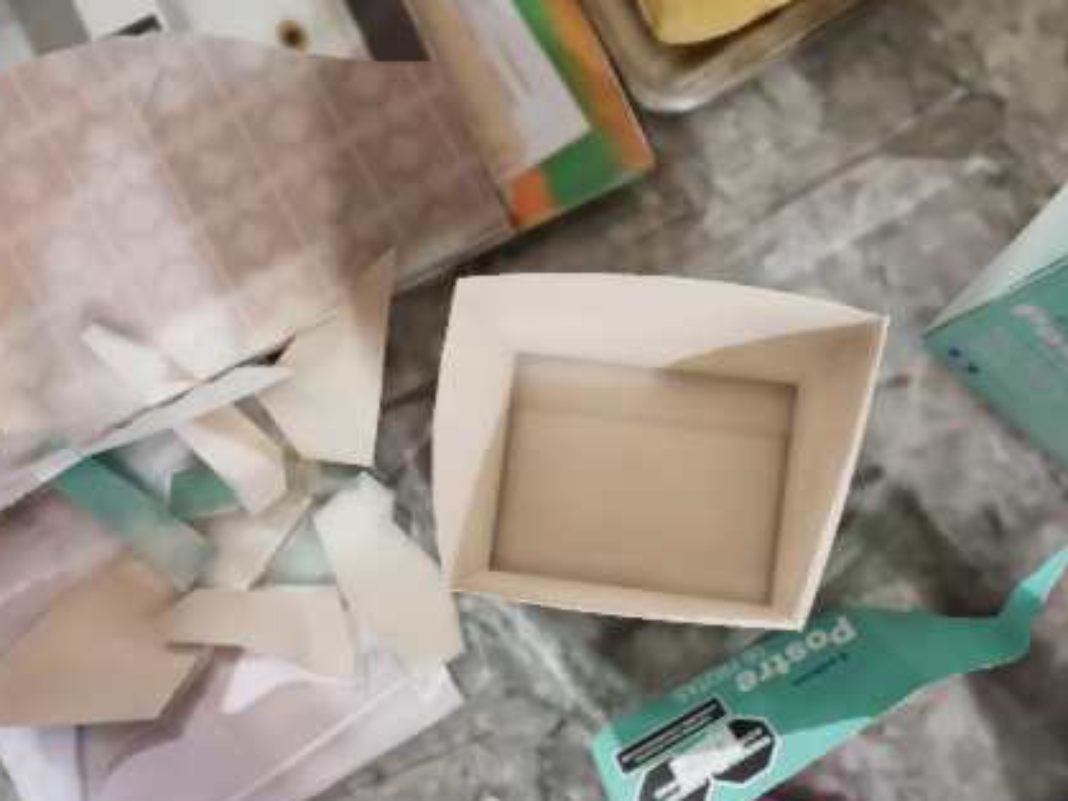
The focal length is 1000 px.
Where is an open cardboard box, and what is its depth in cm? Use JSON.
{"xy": [750, 470], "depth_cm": 36.0}
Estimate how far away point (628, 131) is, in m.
0.354
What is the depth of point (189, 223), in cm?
35.4
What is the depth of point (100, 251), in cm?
35.4
